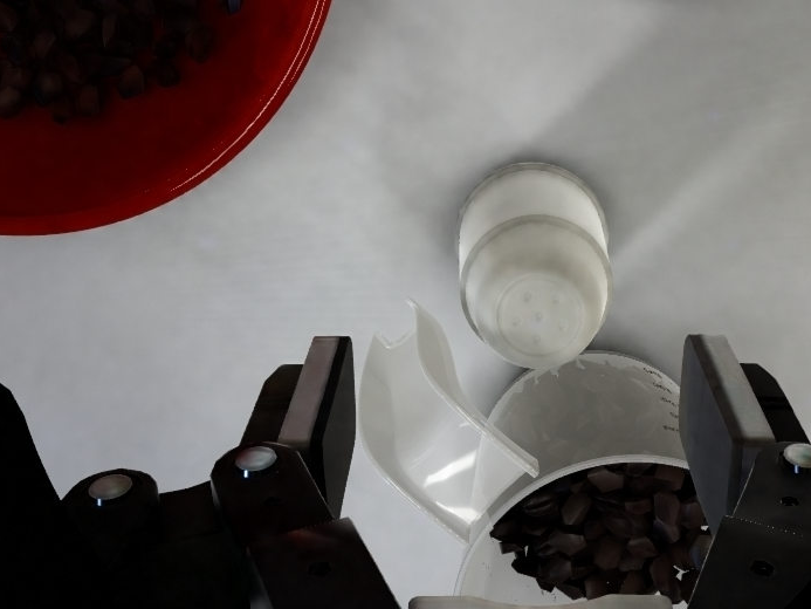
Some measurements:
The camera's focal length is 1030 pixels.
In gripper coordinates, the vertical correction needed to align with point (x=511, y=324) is 12 mm down.
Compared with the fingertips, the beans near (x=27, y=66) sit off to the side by 130 mm left.
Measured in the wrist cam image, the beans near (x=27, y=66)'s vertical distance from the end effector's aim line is 34 mm up.
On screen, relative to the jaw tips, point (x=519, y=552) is lower.
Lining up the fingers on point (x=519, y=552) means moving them 4 mm right and 106 mm down.
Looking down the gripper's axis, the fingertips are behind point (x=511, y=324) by 42 mm.
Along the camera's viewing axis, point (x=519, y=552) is 304 mm out.
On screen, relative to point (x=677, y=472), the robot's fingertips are higher.
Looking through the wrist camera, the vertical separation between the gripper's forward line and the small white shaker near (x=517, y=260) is 2 mm up.
